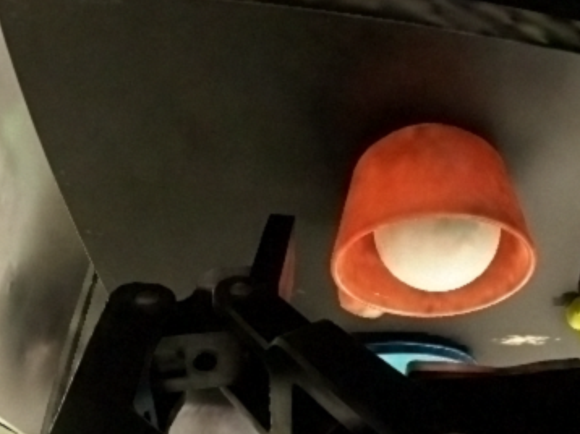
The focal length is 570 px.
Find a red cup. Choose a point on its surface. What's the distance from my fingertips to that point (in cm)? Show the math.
Where the fingertips would meet: at (439, 234), depth ≈ 17.1 cm
Red cup: at (381, 185), depth ≈ 15.2 cm
Ahead = object depth - fingertip depth = 15.2 - 17.1 = -1.9 cm
Right of the fingertips ≈ -1.8 cm
Down from the fingertips ≈ -1.7 cm
Total distance = √(ahead² + right² + down²) = √((-1.9)² + (-1.8)² + (-1.7)²) = 3.1 cm
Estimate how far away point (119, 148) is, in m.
0.186
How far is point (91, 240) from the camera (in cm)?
23.2
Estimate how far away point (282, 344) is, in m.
0.089
